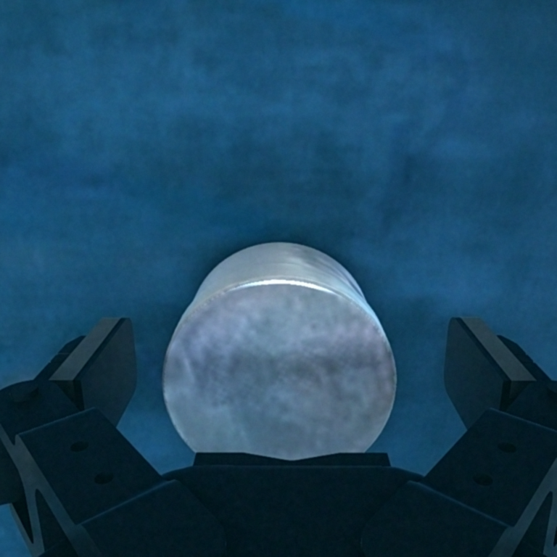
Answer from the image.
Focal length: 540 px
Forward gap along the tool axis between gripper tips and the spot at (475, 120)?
In the gripper's forward direction, the gap from the tips to the spot at (475, 120) measures 0.8 in.
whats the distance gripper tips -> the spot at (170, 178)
Straight-line range from the fingertips to the spot at (170, 178): 2.3 in.
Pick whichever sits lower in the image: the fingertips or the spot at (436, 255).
The fingertips are lower in the image.
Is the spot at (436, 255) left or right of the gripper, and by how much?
Measured sideways from the fingers, the position of the spot at (436, 255) is 1.8 in right.
